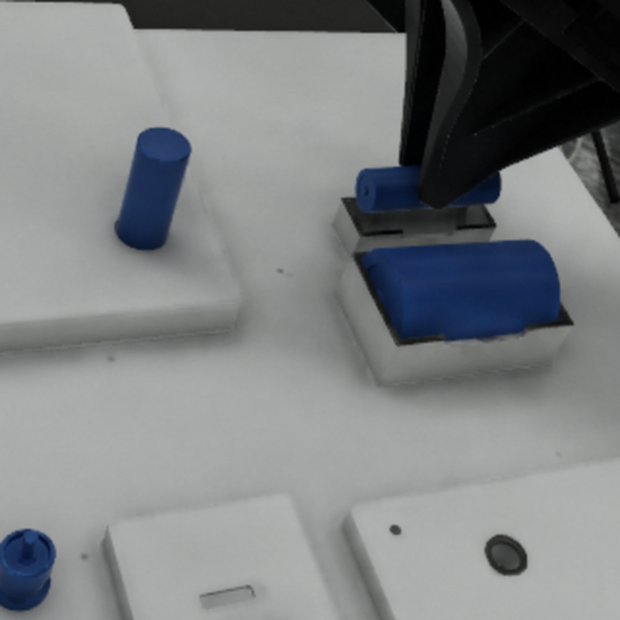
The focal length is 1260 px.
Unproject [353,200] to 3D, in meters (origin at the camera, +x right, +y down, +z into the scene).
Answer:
(0.015, -0.038, 0.430)

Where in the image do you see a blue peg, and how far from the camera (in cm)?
(163, 169), 36.4 cm

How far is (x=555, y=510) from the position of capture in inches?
14.45

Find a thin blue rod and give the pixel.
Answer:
[403, 183]

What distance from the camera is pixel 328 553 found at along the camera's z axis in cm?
34.8

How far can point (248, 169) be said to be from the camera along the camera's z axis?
0.446m

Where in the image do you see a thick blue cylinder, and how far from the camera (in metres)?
[413, 281], 0.382 metres

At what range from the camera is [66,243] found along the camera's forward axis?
1.247 ft

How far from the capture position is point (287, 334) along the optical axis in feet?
1.306

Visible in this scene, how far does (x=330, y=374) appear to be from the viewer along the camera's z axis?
0.391m

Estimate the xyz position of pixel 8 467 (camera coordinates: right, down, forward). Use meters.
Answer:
(-0.079, 0.041, 0.340)

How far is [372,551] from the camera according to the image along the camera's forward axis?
0.341 meters

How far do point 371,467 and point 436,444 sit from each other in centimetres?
2.5

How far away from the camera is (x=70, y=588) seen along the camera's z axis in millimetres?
321
